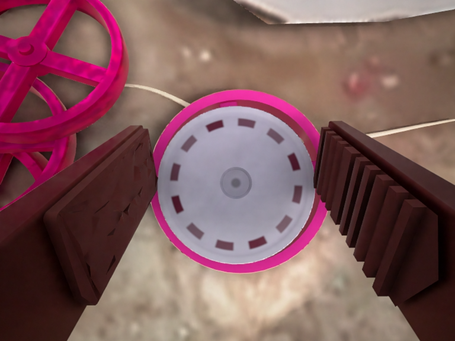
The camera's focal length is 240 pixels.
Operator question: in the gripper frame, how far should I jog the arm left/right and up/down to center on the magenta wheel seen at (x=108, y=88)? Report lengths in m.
Left 0.044 m, up 0.019 m.

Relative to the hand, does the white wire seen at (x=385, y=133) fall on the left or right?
Right.

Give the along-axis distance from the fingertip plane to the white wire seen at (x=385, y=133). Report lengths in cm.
1.6 cm.

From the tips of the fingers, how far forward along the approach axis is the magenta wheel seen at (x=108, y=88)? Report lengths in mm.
15 mm.

